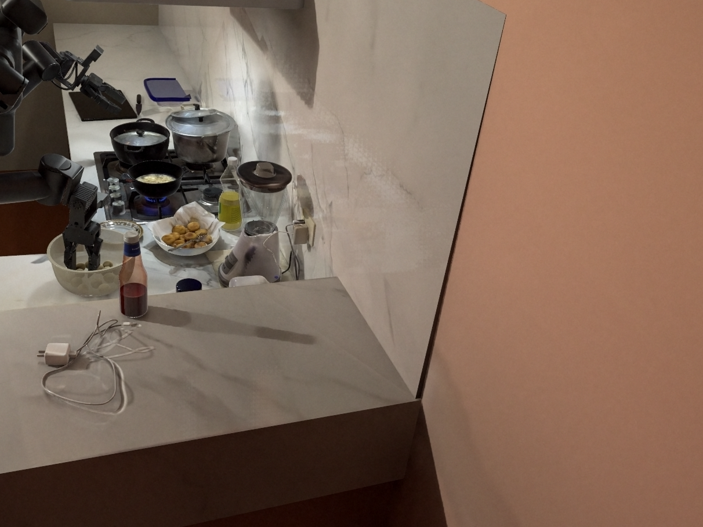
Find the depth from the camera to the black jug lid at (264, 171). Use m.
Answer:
2.04 m
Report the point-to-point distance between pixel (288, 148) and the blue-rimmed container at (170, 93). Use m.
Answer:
1.29 m
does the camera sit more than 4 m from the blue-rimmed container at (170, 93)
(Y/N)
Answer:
N
